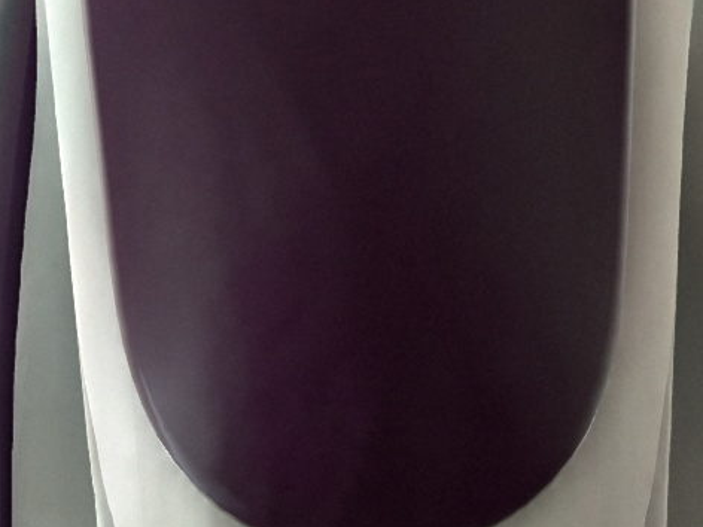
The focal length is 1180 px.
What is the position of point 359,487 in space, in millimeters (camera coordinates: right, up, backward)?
(0, -11, -62)

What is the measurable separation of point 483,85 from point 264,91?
0.034 feet

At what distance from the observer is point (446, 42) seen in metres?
0.054

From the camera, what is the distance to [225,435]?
62 mm

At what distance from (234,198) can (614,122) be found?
0.019m

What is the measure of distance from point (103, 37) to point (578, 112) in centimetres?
2.4

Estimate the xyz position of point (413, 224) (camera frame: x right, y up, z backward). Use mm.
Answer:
(3, 2, -56)

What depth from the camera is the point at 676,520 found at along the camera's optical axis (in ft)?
0.400

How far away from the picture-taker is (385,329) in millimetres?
58

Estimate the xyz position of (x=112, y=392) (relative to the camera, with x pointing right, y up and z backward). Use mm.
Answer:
(-14, -8, -70)

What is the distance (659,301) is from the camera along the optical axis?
0.071m

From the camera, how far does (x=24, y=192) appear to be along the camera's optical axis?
130 mm

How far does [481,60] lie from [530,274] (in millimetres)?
11

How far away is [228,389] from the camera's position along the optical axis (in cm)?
6.1

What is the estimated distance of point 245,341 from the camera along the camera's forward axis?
2.33 inches

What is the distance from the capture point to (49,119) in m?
0.125

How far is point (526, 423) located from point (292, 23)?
2.4cm
